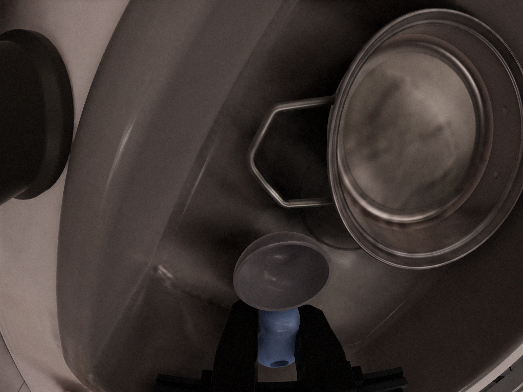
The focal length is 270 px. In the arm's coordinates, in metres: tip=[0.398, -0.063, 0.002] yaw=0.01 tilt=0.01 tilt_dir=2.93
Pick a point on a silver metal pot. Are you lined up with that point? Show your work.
Silver metal pot: at (446, 178)
Spot straight below the gripper: (276, 294)
Error right in the picture ≈ 0.083 m
Error up in the picture ≈ 0.069 m
Picture right, in the arm's axes = (cos(yaw), sin(yaw)) = (cos(0.01), sin(0.01)) = (1.000, 0.010)
Picture up, in the arm's axes = (-sin(yaw), cos(yaw)) = (-0.010, 1.000)
Move = error right * picture right + error up * picture up = 0.083 * (1.000, 0.010) + 0.069 * (-0.010, 1.000) = (0.082, 0.070) m
Goal = tip + move = (0.398, -0.063) + (0.082, 0.070) = (0.480, 0.007) m
Length of the move = sqrt(0.082^2 + 0.070^2) = 0.108 m
Lined up (within 0.02 m)? 0.108 >= 0.02, so no
